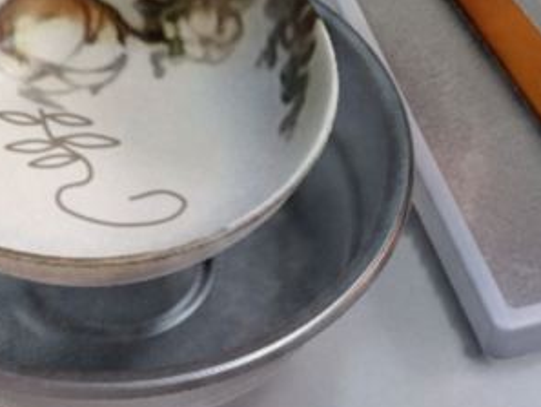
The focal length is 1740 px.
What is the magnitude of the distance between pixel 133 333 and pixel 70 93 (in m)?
0.10

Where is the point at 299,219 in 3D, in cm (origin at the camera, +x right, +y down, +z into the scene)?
(1.2, 0.7, 72.2)

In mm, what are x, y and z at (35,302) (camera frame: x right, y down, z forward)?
(-93, 39, 693)

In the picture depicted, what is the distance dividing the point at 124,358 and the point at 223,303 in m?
0.05

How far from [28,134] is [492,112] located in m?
0.20

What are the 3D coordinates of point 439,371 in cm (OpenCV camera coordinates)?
(6.6, 6.6, 68.0)

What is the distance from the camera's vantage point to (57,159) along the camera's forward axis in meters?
0.66

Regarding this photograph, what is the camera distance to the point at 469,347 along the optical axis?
0.69 meters

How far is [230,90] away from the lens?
683mm

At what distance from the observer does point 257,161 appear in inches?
25.89

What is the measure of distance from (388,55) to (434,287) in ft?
0.38

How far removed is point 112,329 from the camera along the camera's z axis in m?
0.68

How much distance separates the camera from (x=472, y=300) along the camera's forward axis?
685 millimetres

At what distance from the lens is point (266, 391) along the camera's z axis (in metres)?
0.67

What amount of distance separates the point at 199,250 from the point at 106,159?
95 millimetres

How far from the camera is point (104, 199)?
0.65m

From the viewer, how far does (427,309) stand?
2.295ft
